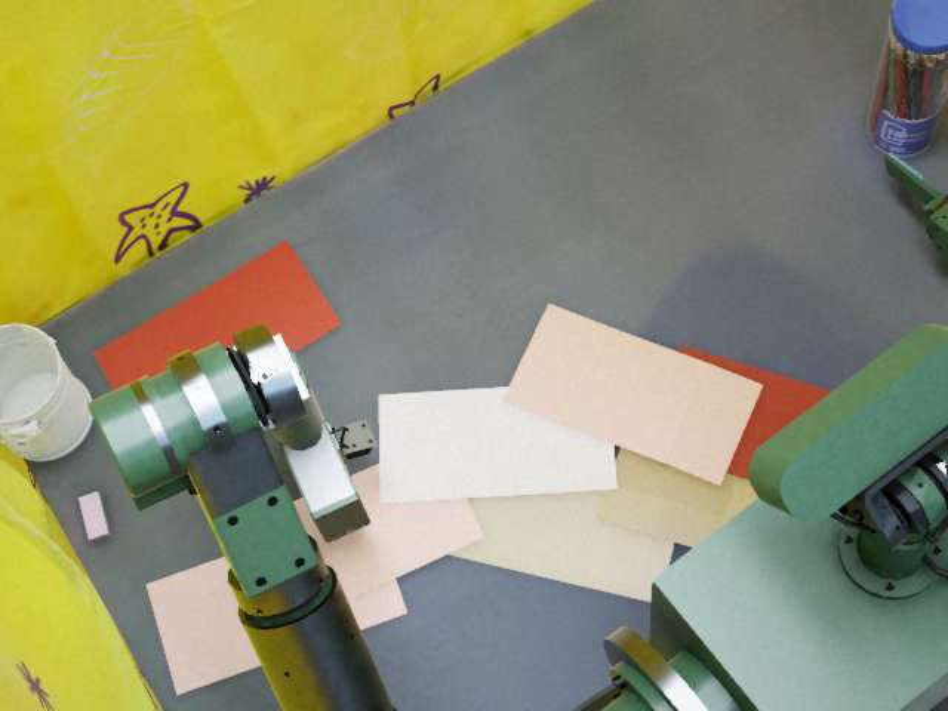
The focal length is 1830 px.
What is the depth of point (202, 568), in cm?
168.3
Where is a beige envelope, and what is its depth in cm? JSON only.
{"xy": [548, 531], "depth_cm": 166.9}
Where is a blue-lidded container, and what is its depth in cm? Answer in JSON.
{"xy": [910, 122], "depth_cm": 172.0}
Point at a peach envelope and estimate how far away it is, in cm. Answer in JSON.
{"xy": [621, 387], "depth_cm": 171.2}
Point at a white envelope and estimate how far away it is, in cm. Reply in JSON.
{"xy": [496, 437], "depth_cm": 170.6}
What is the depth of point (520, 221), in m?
1.792
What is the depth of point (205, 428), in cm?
105.1
